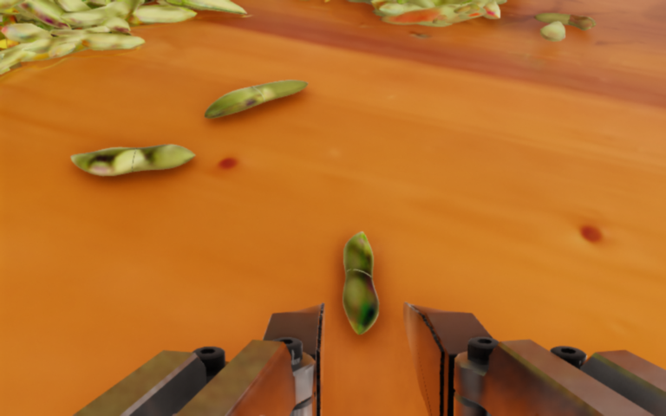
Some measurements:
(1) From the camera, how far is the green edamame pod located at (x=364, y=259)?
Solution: Estimated at 18.3 cm.
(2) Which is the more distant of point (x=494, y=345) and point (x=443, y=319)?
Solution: Point (x=443, y=319) is further away.
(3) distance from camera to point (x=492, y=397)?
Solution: I'd estimate 8.9 cm.
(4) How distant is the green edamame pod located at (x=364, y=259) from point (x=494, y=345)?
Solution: That's roughly 8.9 cm.
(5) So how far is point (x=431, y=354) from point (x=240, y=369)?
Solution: Approximately 5.4 cm.
